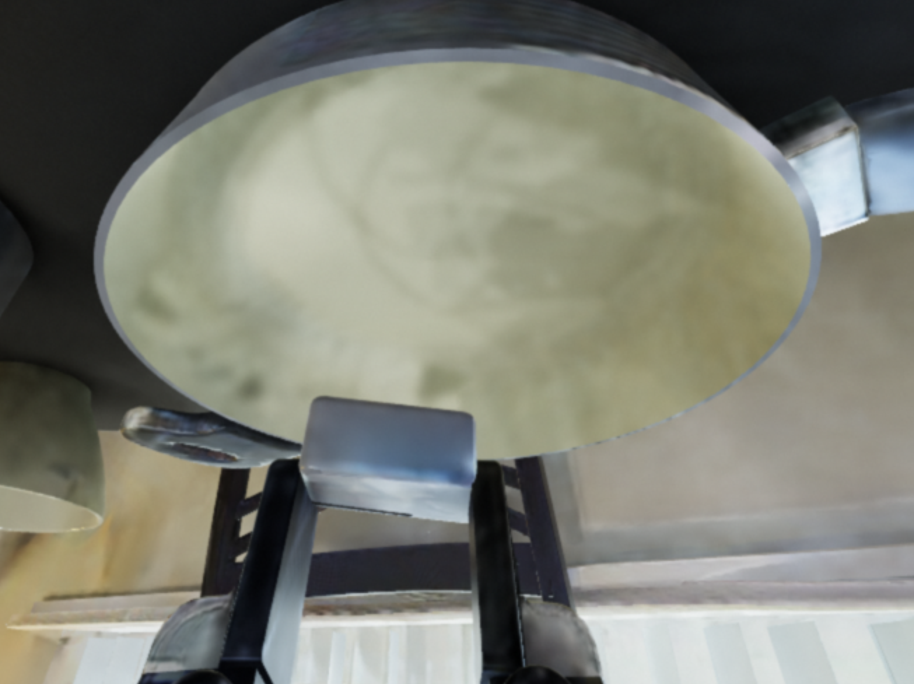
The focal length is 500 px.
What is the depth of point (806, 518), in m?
0.49
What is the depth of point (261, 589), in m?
0.08
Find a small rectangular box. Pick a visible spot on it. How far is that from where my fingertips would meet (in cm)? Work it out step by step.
Where the fingertips would meet: at (392, 478), depth ≈ 11.2 cm
Small rectangular box: at (389, 460), depth ≈ 9.7 cm
Forward = object depth - fingertip depth = 9.7 - 11.2 = -1.5 cm
Right of the fingertips ≈ 0.1 cm
Down from the fingertips ≈ -0.9 cm
Distance = sqrt(forward^2 + right^2 + down^2) = sqrt((-1.5)^2 + 0.1^2 + (-0.9)^2) = 1.8 cm
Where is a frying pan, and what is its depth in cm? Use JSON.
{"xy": [634, 235], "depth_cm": 25.1}
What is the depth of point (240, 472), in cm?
68.0
